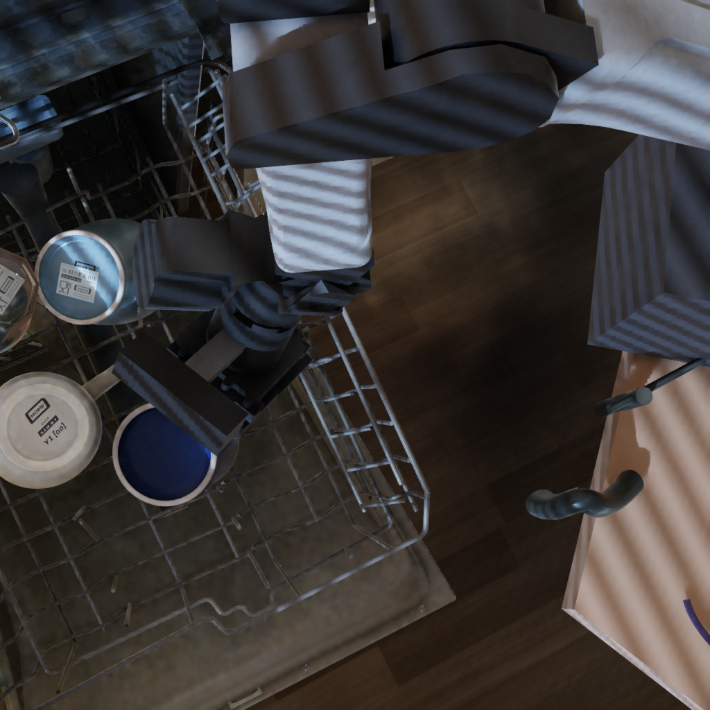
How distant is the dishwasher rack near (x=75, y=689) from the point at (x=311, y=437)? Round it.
Close to 31 centimetres.
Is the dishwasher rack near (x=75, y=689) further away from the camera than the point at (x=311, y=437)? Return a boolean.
false
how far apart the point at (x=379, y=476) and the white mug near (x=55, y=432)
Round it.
Close to 38 centimetres.
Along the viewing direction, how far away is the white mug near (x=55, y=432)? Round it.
The camera is 78 centimetres from the white mug near (x=55, y=432).
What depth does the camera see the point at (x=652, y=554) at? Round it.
The point at (x=652, y=554) sits about 70 centimetres away.
